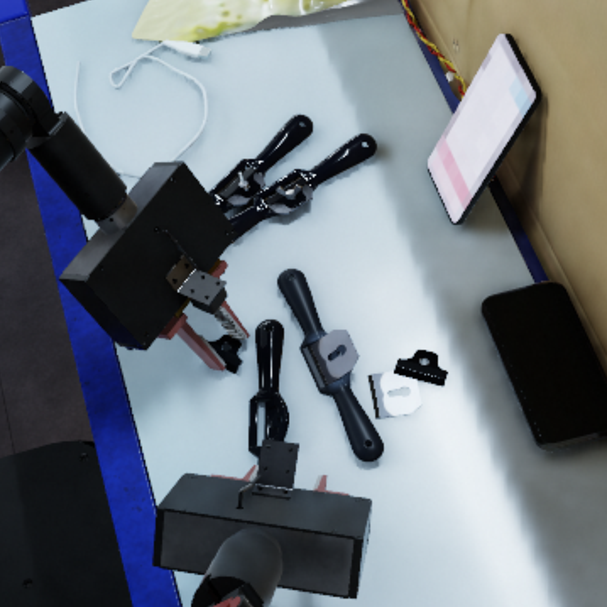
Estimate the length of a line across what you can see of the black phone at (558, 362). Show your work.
Physical span ~ 7.8 cm
Endpoints: (510, 383), (593, 348)
Span in the image = sqrt((593 - 510)**2 + (383 - 348)**2) = 90 px
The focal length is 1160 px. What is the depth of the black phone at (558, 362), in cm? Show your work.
Distance = focal length * physical span / span in the image = 1160 * 7.8 / 90 = 100.5 cm
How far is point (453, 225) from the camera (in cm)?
109.2
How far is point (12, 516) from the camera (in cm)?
151.7
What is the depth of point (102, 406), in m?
1.075
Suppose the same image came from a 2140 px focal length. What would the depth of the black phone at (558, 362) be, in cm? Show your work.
Distance = focal length * physical span / span in the image = 2140 * 7.8 / 90 = 185.5 cm
